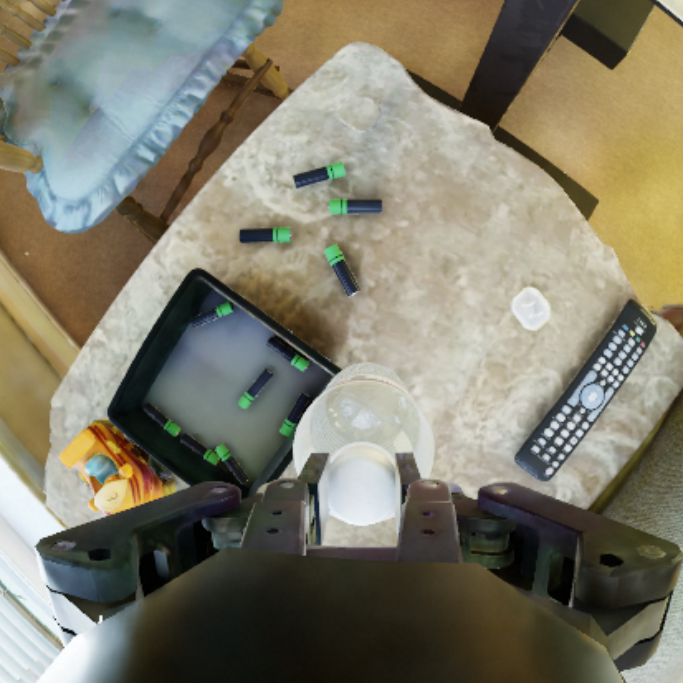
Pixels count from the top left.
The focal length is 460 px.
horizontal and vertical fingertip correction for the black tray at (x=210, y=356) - Left: 0.152 m; up: 0.027 m
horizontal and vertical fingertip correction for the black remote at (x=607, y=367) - Right: 0.236 m; up: 0.017 m
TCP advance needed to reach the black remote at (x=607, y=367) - 0.250 m
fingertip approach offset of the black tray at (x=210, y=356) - 0.265 m
